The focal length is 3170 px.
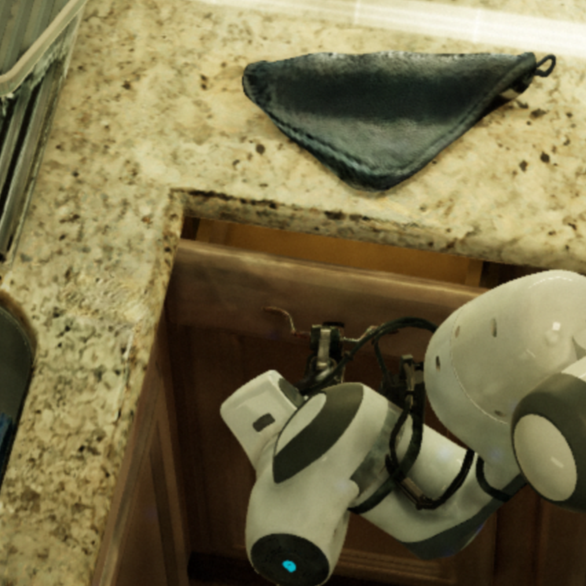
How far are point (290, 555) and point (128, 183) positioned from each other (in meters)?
0.432

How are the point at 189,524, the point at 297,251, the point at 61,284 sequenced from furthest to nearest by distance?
1. the point at 189,524
2. the point at 297,251
3. the point at 61,284

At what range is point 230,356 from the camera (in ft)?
10.501

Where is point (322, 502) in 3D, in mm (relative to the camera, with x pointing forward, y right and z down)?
(2673, 25, 177)

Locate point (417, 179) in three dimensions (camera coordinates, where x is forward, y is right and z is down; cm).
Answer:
(292.3, 11.5, -10.5)

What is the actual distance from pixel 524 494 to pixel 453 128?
1.860ft

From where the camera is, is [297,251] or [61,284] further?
[297,251]

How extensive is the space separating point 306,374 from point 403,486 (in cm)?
26.3

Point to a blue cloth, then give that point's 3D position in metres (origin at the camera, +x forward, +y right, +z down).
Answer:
[336, 121], at (2.935, 0.040, -0.158)

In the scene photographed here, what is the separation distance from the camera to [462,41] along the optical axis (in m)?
3.001

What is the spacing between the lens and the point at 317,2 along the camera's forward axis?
9.937 feet

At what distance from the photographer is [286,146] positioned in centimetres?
294.5

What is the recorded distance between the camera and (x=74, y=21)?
3.003 m

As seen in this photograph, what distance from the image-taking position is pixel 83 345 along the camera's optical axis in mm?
2841

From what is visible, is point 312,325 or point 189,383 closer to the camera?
point 312,325

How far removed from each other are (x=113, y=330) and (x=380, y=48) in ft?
1.280

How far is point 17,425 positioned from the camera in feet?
9.204

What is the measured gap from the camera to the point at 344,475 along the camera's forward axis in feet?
8.755
